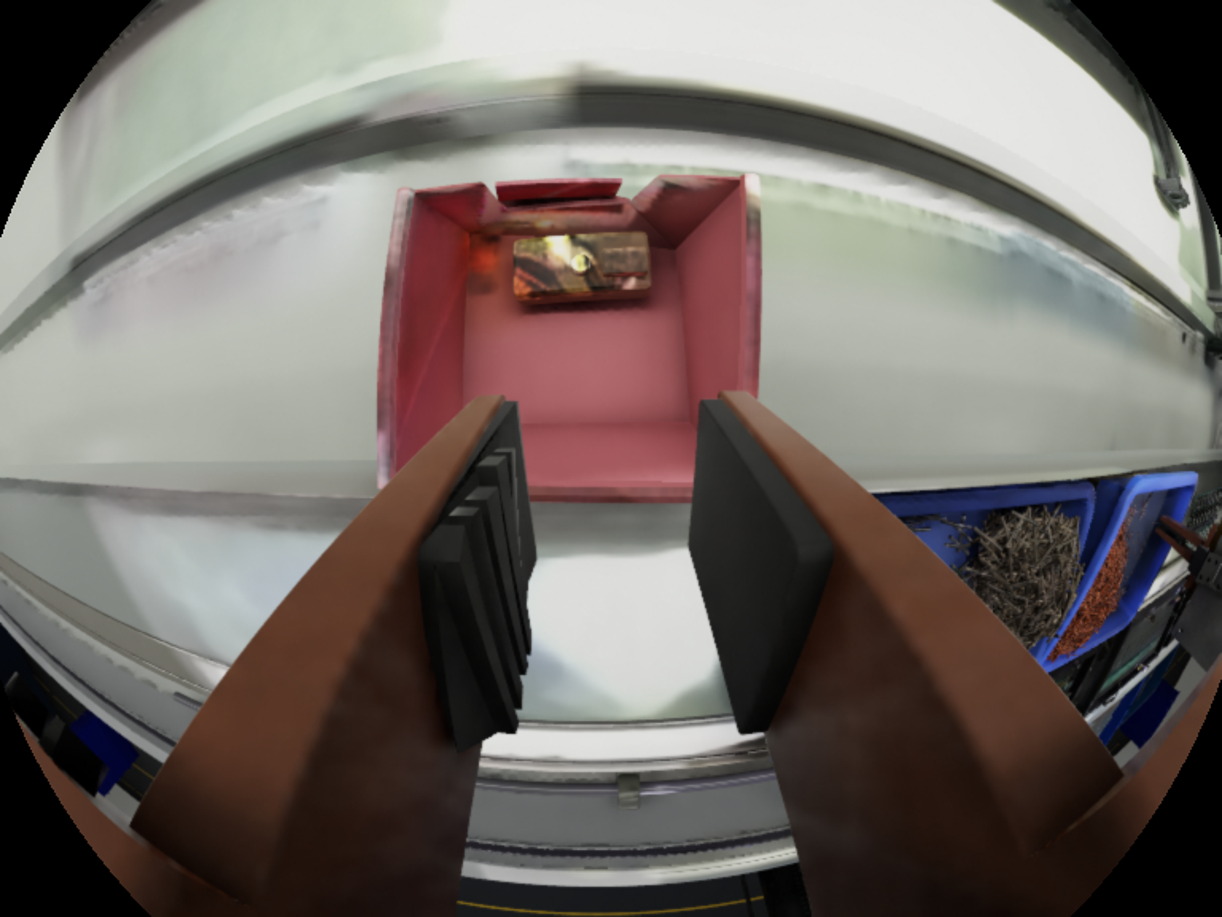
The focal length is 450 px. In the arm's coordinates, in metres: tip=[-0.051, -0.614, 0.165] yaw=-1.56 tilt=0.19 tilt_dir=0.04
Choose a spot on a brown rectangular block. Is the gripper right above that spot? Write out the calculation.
Brown rectangular block: pixel (537, 258)
Where the gripper would land: (606, 389)
Gap right in the picture ~ -0.029 m
Gap up in the picture ~ 0.059 m
Picture right, in the arm's axes = (cos(yaw), sin(yaw)) = (cos(-1.56), sin(-1.56)) = (0.011, -1.000)
Picture up, in the arm's axes = (-sin(yaw), cos(yaw)) = (1.000, 0.011)
Move = gap right * picture right + gap up * picture up = -0.029 * (0.011, -1.000) + 0.059 * (1.000, 0.011) = (0.059, 0.030) m
Target = tip + move = (-0.051, -0.614) + (0.059, 0.030) = (0.008, -0.584) m
Length of the move = sqrt(0.059**2 + 0.030**2) = 0.066 m
Lined up (within 0.02 m)? 0.066 >= 0.02, so no
